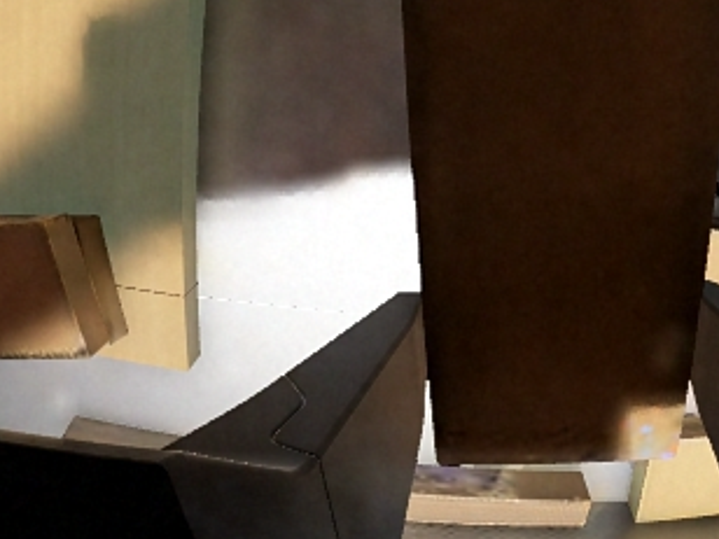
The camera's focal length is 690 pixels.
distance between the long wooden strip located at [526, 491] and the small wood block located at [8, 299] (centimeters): 20
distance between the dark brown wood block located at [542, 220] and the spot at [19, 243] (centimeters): 17
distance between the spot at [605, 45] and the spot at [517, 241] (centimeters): 3
